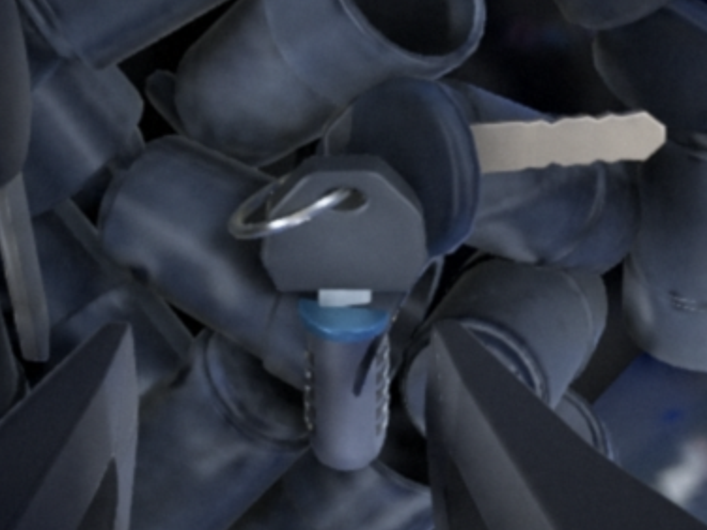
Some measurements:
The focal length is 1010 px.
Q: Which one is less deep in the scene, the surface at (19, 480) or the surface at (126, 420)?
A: surface at (19, 480)
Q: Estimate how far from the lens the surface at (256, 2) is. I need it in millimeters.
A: 128
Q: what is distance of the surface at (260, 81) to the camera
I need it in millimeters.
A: 130
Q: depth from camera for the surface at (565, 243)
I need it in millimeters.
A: 156
